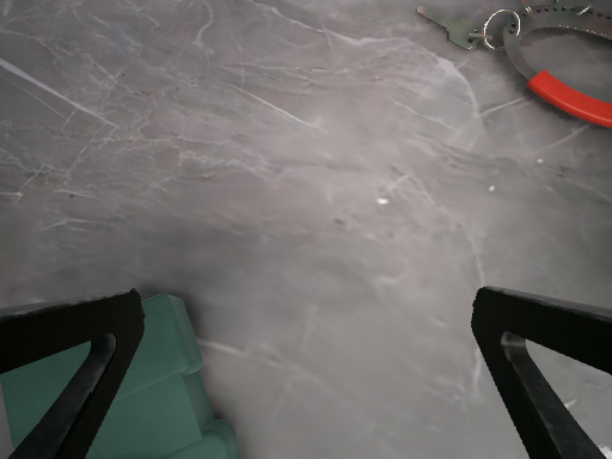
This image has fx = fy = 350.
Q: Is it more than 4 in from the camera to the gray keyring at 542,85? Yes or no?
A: yes
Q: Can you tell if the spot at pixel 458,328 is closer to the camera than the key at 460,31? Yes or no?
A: yes
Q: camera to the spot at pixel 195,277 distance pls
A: ~7.7 in
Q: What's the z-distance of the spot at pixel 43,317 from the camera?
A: ~2.4 in
